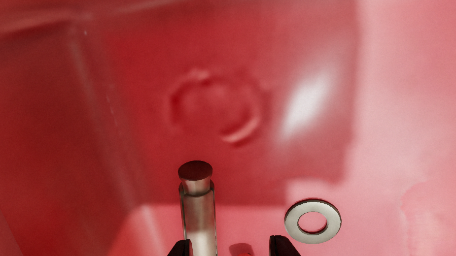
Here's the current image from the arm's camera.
I'm curious how wide the metal washer seen at (289, 223) is. [cm]
1.7
